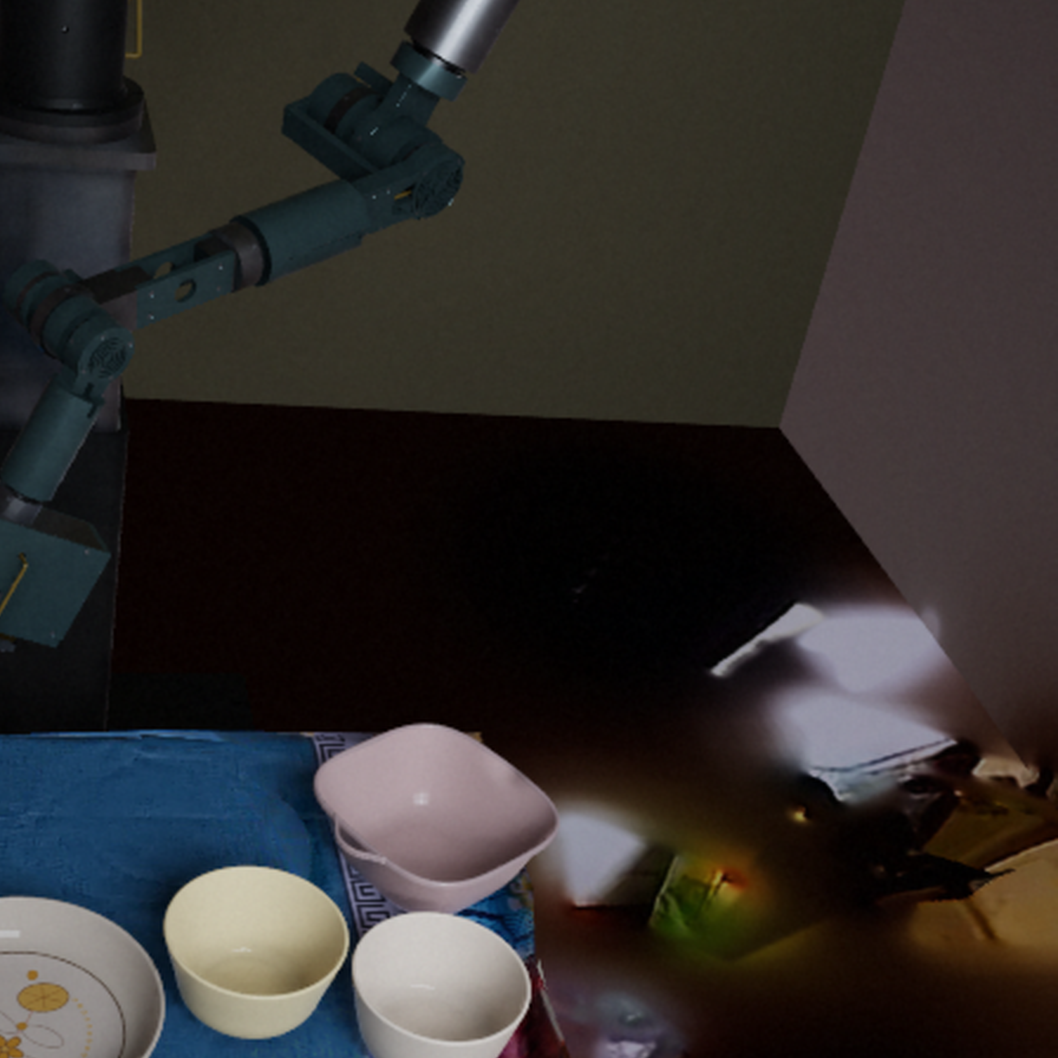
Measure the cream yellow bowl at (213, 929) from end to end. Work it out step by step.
True size: about 11.7 cm
Endpoints: (175, 972), (347, 925)
Size in the image = sqrt((347 - 175)^2 + (972 - 925)^2) = 178 px
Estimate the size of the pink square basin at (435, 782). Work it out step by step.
True size: about 14.8 cm
Endpoints: (361, 743), (502, 885)
Size in the image = sqrt((502 - 361)^2 + (885 - 743)^2) = 200 px
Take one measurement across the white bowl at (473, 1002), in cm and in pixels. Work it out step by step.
True size: about 11.1 cm
Endpoints: (354, 998), (528, 998)
Size in the image = 528 - 354 = 174 px
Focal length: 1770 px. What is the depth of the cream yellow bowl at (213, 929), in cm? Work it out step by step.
Depth = focal length * true size / size in the image = 1770 * 11.7 / 178 = 116.3 cm
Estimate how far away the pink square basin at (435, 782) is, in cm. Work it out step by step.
Depth = focal length * true size / size in the image = 1770 * 14.8 / 200 = 131.0 cm
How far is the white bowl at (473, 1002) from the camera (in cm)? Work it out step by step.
Depth = focal length * true size / size in the image = 1770 * 11.1 / 174 = 112.9 cm
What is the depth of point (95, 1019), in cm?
112.1
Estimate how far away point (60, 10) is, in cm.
133.1
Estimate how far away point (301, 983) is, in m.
1.160
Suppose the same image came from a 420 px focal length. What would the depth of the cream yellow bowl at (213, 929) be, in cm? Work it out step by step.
Depth = focal length * true size / size in the image = 420 * 11.7 / 178 = 27.6 cm
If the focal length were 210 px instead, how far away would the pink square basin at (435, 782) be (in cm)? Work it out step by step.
Depth = focal length * true size / size in the image = 210 * 14.8 / 200 = 15.5 cm
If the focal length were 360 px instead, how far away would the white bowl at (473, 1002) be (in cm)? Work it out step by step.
Depth = focal length * true size / size in the image = 360 * 11.1 / 174 = 23.0 cm
